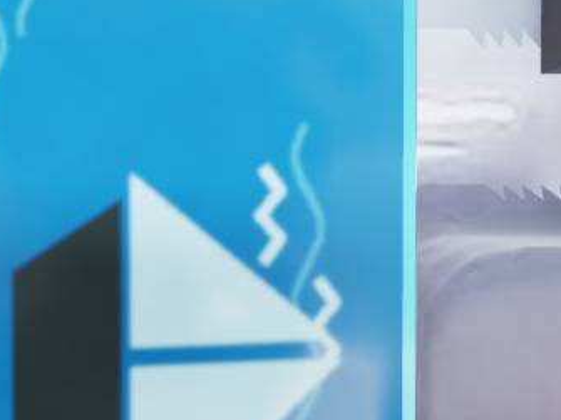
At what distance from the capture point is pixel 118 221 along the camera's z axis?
4.41 inches

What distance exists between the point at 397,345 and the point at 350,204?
0.014 meters

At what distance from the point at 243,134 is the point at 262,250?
0.011m

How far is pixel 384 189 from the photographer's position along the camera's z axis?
0.376 ft

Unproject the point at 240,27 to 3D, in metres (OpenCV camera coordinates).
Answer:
(-0.004, -0.017, 0.113)

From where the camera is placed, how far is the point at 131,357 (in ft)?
0.367

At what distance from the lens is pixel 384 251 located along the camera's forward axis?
11.4 centimetres

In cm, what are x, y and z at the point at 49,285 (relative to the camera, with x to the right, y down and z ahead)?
(-2.2, 0.7, 11.1)

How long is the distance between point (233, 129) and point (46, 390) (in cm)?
3.0

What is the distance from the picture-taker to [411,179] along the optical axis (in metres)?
0.115

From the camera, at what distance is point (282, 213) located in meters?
0.113

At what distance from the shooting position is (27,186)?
0.365ft

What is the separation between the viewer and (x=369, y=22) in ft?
0.376

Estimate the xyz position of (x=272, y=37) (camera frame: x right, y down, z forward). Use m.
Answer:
(-0.001, -0.016, 0.113)

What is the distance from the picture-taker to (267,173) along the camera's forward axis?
0.113m
